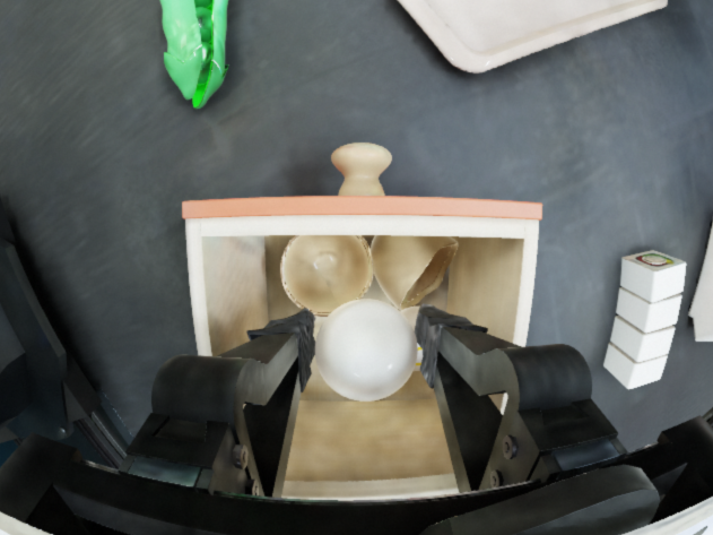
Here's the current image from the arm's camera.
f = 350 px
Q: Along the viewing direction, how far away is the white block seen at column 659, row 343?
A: 17.9 cm.
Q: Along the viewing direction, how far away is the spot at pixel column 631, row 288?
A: 19.2 cm.
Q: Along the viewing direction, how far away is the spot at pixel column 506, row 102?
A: 17.6 cm.
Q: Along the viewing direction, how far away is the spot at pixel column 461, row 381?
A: 10.9 cm.
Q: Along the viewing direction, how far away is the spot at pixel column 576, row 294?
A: 20.8 cm.
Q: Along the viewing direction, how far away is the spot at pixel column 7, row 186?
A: 18.2 cm.
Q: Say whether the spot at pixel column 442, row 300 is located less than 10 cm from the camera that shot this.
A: Nope.
